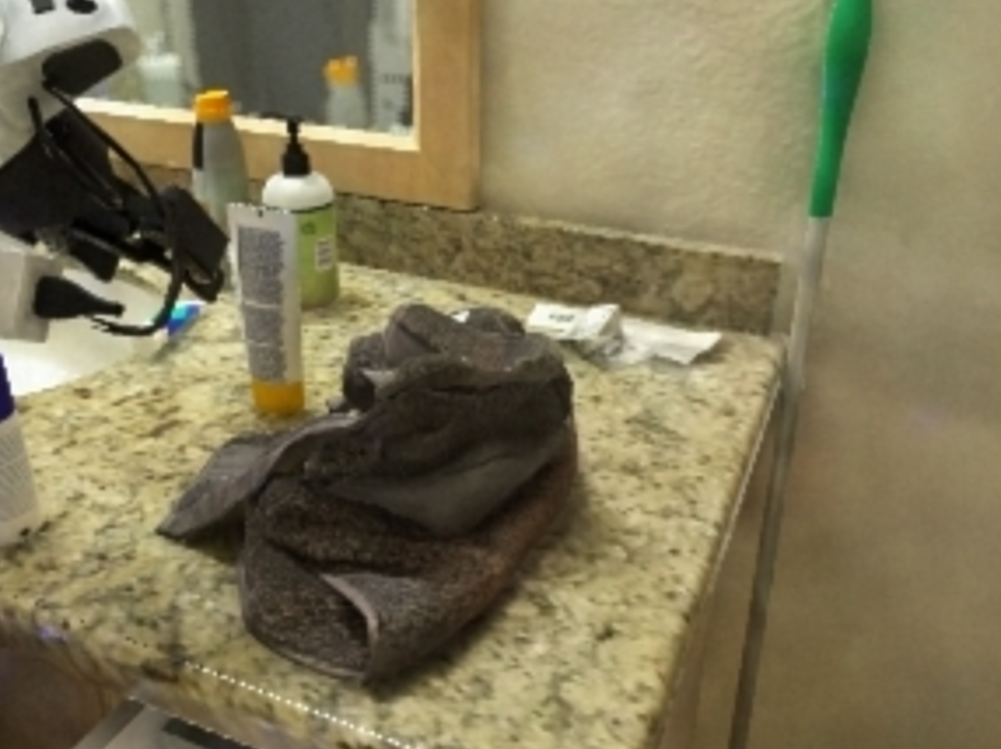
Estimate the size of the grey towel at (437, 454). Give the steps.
Real span: about 23.5 cm
Edge pixels: (241, 618), (559, 353)
Span in pixels = sqrt((559 - 241)^2 + (618 - 353)^2) = 414 px
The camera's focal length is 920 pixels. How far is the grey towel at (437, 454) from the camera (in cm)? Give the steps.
Distance = focal length * real span / span in pixels = 920 * 23.5 / 414 = 52.2 cm
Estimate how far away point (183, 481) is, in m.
0.636
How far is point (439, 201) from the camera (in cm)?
94.0
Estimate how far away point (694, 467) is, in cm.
66.1
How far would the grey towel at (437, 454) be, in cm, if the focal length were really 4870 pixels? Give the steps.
Distance = focal length * real span / span in pixels = 4870 * 23.5 / 414 = 276.4 cm
